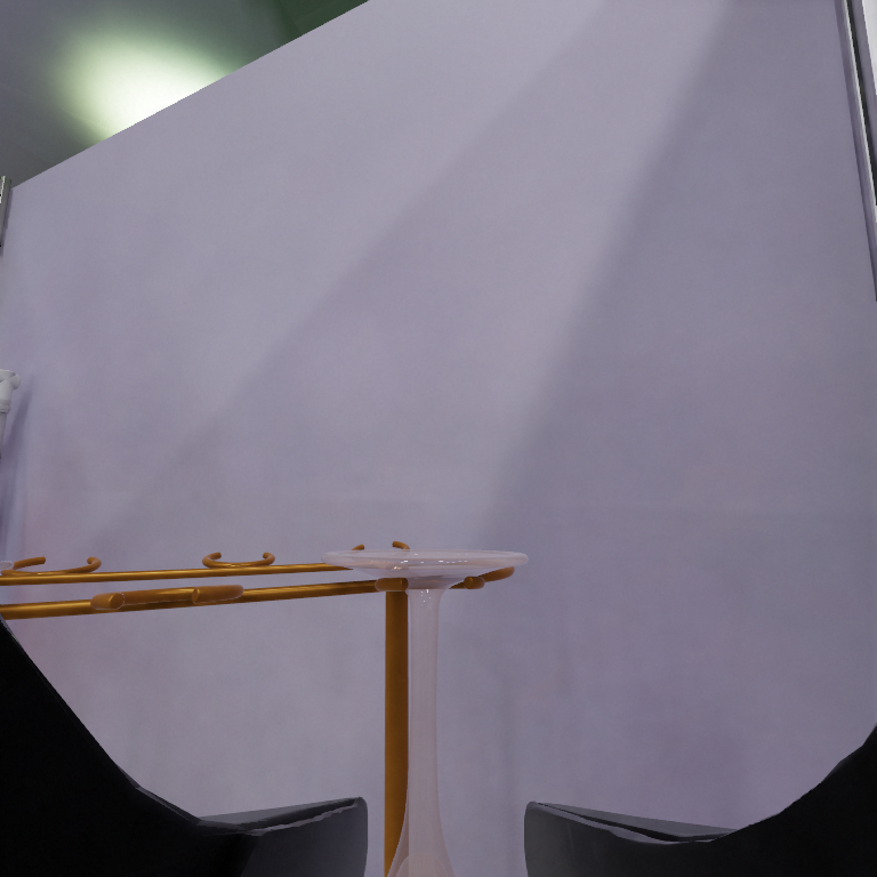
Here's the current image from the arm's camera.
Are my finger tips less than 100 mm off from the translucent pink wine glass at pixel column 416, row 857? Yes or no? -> Yes.
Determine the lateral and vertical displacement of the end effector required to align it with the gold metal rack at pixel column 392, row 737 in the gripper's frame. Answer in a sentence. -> The alignment correction needed for the gold metal rack at pixel column 392, row 737 in the gripper's frame is 21 mm to the left and 57 mm down.
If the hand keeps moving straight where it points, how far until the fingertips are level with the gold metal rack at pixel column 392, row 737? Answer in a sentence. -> That'd be 84 mm.
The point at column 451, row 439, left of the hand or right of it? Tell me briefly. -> The point at column 451, row 439? right.
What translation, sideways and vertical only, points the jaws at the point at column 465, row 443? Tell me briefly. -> About 22 mm to the right and 51 mm up.
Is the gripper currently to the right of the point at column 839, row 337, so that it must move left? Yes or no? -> No.
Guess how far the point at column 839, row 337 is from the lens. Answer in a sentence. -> I'd say 279 mm.
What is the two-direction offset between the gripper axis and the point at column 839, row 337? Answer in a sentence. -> The sideways and vertical offset from the gripper's axis to the point at column 839, row 337 is 267 mm to the right and 128 mm up.
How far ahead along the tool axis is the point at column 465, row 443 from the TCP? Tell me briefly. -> Looks like 289 mm.
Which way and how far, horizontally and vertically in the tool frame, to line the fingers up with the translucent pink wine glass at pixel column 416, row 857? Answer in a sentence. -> To line the gripper up with the translucent pink wine glass at pixel column 416, row 857 in its own frame, it should move 8 mm to the left and 50 mm down.
